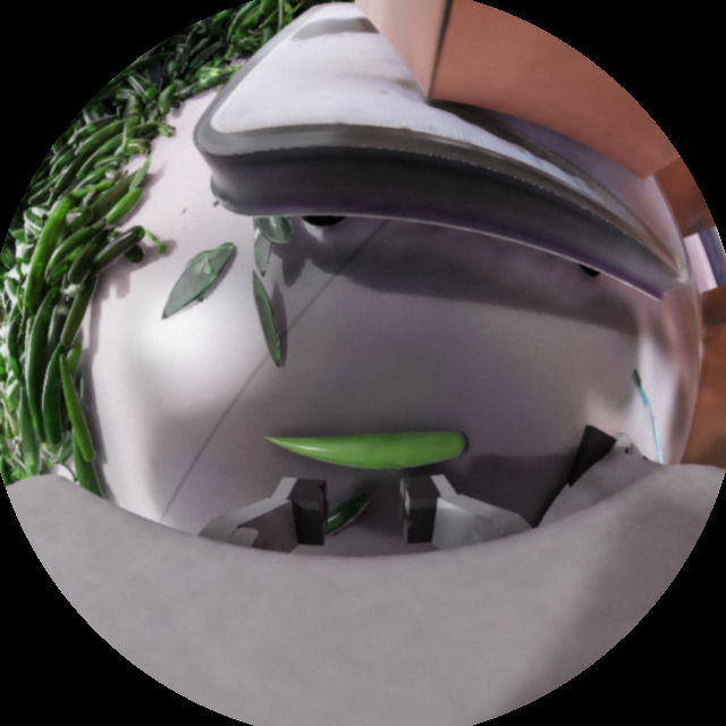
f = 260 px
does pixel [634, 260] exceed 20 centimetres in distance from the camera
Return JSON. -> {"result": false}
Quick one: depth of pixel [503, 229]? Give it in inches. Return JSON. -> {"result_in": 3.5}
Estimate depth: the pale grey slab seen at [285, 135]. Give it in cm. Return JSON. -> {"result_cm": 5.9}
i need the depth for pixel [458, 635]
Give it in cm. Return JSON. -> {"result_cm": 1.7}
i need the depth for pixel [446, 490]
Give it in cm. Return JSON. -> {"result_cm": 6.9}
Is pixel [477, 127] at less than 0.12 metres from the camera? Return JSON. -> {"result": true}
